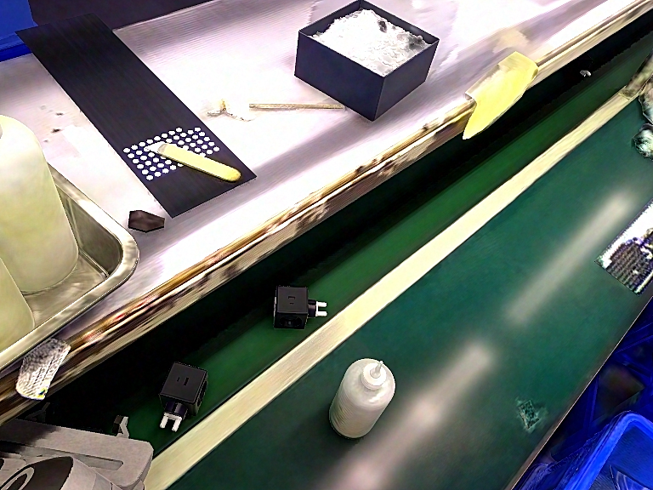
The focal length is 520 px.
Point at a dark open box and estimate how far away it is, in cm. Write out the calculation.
Location: (351, 82)
Endpoints: (305, 26), (418, 86)
Size in the image = sqrt((418 - 305)^2 + (86 - 26)^2) = 128 px
Real size ≈ 17.8 cm
Distance from the camera = focal length * real size / size in the image = 520 * 17.8 / 128 = 72.3 cm
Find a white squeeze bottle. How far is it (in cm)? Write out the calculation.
Location: (362, 413)
Endpoints: (338, 387), (383, 410)
Size in the image = sqrt((383 - 338)^2 + (410 - 387)^2) = 51 px
Real size ≈ 7.2 cm
Distance from the camera = focal length * real size / size in the image = 520 * 7.2 / 51 = 73.4 cm
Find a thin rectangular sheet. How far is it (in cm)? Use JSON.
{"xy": [144, 111], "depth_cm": 63.7}
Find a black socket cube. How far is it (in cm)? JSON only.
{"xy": [183, 399], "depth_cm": 77.8}
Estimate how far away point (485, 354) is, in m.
0.978
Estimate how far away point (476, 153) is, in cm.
133.3
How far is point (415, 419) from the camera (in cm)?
87.9
